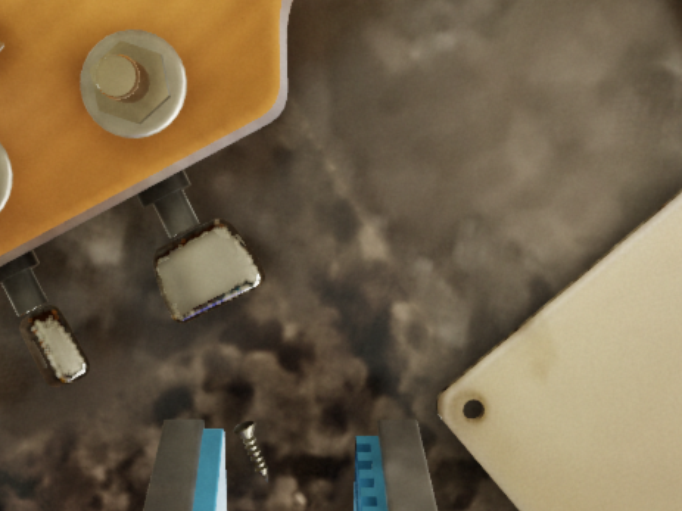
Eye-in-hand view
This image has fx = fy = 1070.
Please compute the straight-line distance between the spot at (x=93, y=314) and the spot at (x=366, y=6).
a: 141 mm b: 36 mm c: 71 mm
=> c
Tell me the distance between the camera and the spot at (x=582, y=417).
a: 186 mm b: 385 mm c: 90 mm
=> a
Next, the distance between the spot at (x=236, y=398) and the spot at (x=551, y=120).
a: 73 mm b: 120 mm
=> a
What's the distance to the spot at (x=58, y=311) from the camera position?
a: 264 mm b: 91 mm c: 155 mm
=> c
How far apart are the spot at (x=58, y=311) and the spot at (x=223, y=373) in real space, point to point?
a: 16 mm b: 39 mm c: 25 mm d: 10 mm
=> b
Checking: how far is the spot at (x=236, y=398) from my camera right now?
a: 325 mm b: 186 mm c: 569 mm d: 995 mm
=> b
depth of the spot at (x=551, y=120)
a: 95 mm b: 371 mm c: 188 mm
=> c
